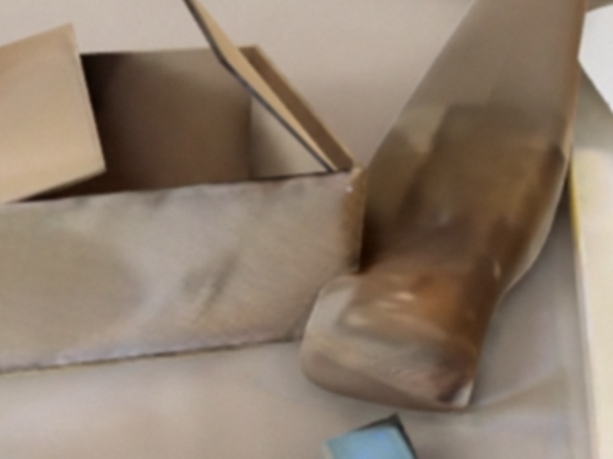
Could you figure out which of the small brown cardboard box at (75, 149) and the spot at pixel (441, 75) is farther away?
spot at pixel (441, 75)

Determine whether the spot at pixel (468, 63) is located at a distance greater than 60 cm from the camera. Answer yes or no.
no

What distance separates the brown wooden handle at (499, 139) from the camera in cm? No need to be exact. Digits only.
37

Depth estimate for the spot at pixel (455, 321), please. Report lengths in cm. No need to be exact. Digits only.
32

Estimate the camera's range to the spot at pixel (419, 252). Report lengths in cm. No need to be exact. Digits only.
34

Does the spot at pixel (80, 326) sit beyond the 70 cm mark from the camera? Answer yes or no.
no

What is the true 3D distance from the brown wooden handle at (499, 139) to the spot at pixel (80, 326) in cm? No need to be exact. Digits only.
11

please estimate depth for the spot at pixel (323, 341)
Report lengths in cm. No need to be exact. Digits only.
32

